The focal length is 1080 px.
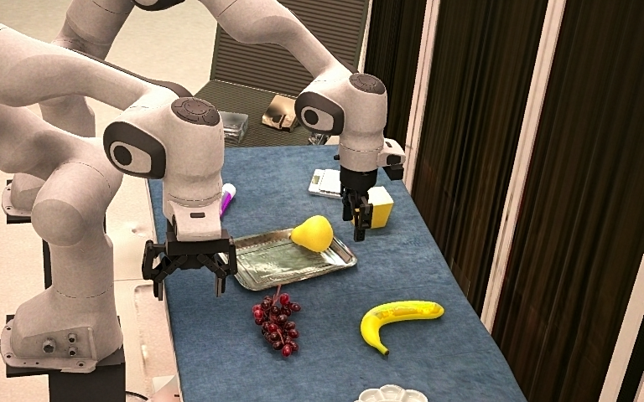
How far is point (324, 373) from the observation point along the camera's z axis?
203.1 centimetres

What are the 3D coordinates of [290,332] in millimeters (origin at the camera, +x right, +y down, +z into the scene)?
(-60, 252, 2084)

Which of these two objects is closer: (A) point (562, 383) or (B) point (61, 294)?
(B) point (61, 294)

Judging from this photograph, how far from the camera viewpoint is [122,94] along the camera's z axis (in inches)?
65.88

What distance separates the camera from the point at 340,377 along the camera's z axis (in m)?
2.027

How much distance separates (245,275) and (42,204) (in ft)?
1.981

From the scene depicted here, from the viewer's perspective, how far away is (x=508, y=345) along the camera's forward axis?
252.6 cm

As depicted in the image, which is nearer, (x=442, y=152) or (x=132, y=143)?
(x=132, y=143)

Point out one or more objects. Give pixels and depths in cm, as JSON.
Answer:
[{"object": "red grapes", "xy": [273, 315], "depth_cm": 212.8}, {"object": "yellow pear", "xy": [311, 236], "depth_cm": 232.0}, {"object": "yellow banana", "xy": [369, 327], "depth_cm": 211.1}]

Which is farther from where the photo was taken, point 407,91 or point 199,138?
point 407,91

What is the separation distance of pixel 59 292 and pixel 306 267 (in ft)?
1.887

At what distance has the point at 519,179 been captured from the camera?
237.1 cm

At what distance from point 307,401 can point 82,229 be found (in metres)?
0.519

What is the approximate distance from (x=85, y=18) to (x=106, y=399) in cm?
74.9

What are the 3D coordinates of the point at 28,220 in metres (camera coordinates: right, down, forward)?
(-0.638, 0.043, 2.359)

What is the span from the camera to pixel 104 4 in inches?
83.73

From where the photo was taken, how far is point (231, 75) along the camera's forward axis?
11.909ft

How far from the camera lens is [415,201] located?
9.727 feet
